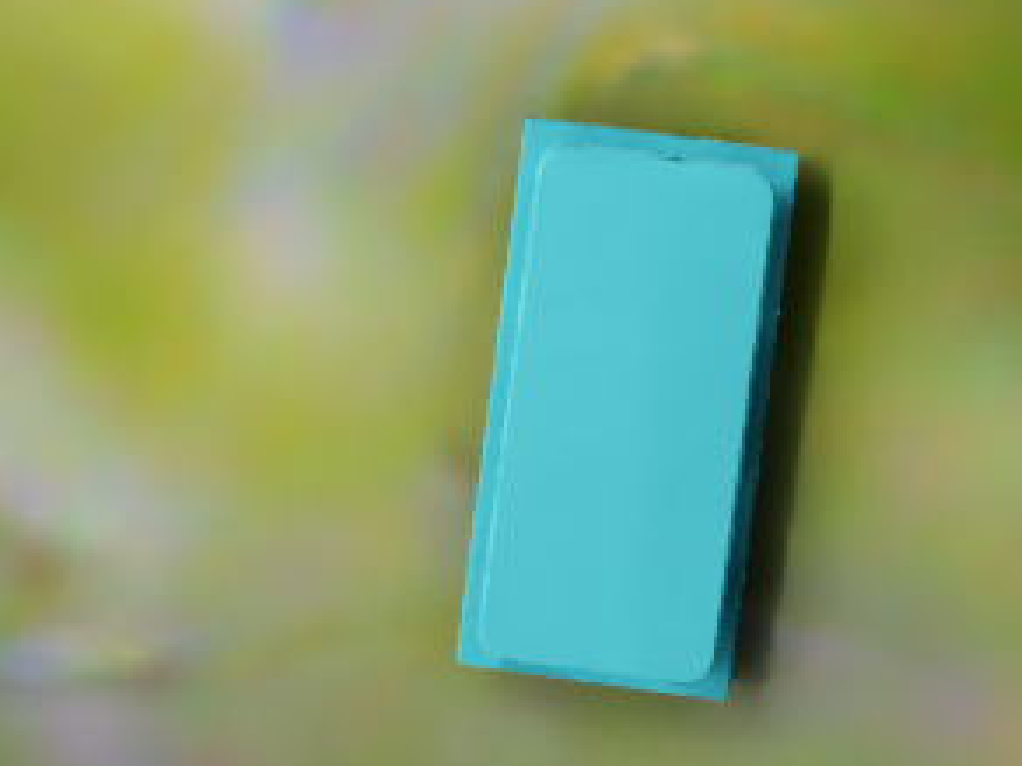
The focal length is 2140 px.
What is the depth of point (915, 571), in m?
0.125
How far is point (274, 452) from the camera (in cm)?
12.6
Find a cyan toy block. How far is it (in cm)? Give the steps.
Location: (617, 508)
Endpoints: (591, 681), (663, 133)
Span in pixels = sqrt((663 - 591)^2 + (681 - 133)^2) = 553 px
Actual span ≈ 3.1 cm
Distance from the camera = focal length * actual span / span in pixels = 2140 * 3.1 / 553 = 12.0 cm
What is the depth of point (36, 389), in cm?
12.7
